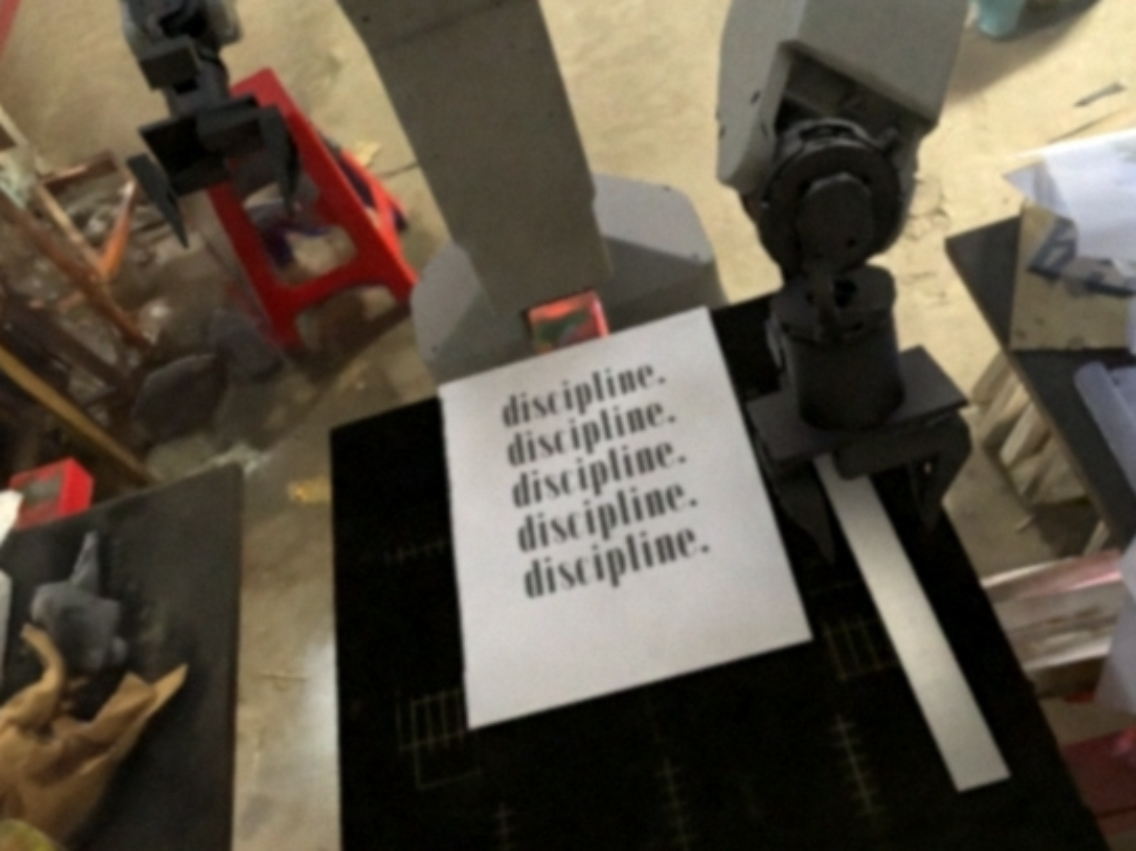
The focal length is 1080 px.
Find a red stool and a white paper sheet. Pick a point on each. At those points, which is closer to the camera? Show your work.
Red stool: at (367, 264), depth ≈ 230.6 cm
White paper sheet: at (586, 576), depth ≈ 69.6 cm
Depths: 69.6 < 230.6
Closer to the camera: white paper sheet
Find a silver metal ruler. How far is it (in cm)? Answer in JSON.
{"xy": [921, 636], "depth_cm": 60.8}
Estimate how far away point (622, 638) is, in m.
0.662
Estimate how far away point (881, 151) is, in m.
0.479
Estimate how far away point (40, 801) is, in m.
0.682
